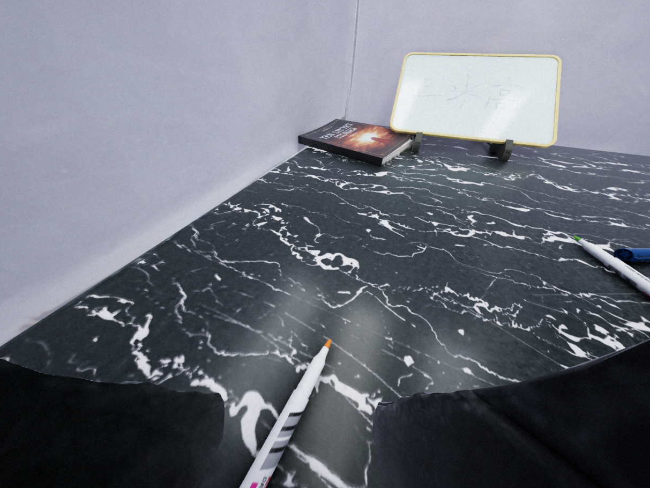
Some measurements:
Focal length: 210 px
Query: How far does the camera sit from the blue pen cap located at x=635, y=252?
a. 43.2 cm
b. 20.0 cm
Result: b
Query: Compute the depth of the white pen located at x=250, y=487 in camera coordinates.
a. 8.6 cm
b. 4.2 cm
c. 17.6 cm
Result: a
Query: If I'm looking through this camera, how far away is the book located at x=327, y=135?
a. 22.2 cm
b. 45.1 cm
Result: b
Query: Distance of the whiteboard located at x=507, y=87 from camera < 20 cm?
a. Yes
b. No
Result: b
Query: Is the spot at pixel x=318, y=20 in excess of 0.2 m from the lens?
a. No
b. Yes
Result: b
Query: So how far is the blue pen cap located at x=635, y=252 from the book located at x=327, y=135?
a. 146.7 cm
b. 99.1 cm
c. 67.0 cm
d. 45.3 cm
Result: d
